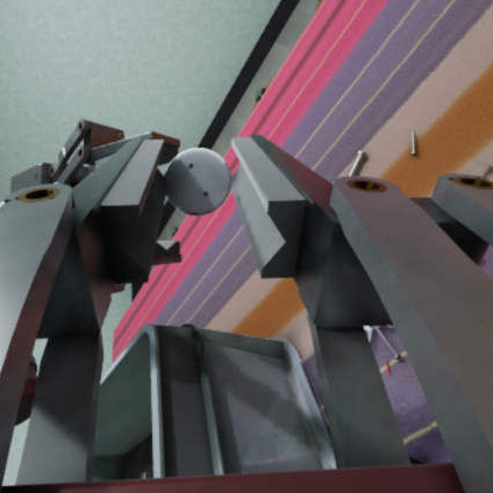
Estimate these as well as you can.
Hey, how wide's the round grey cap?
Approximately 26 mm.
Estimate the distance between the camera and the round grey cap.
Approximately 115 mm.
